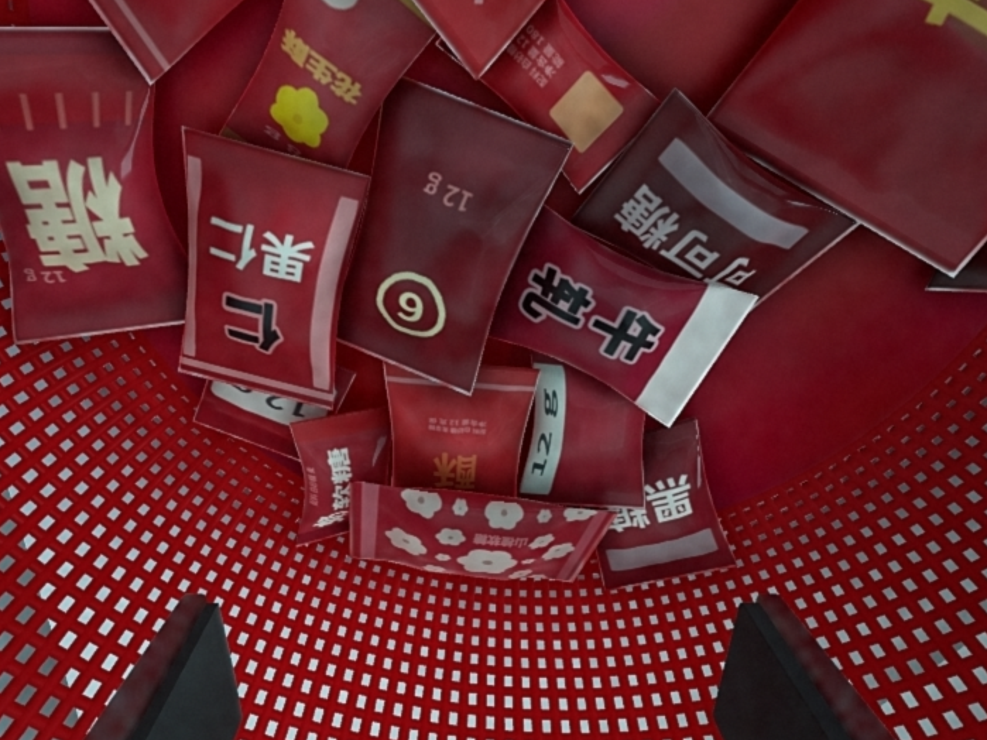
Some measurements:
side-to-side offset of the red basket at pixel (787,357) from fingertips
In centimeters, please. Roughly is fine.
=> It's 8 centimeters right.
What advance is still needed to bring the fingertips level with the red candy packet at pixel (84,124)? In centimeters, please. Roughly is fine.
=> Looks like 5 centimeters.
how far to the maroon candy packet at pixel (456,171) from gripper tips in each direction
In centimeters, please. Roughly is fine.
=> The move is 0 centimeters left, 8 centimeters up and 5 centimeters forward.
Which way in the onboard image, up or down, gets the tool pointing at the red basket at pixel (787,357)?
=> The answer is up.
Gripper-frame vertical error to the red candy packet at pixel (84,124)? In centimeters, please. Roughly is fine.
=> In the tool frame, the vertical correction needed to align with the red candy packet at pixel (84,124) is 9 centimeters up.
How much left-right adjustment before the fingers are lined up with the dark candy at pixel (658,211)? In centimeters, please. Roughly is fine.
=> For the dark candy at pixel (658,211): 4 centimeters right.
